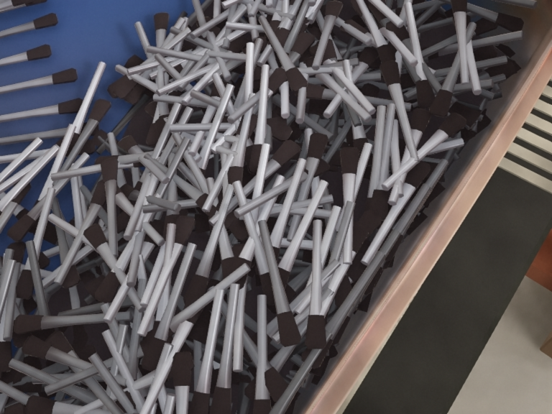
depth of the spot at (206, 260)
225 mm
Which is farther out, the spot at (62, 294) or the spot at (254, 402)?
the spot at (62, 294)
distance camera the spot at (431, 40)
271 mm
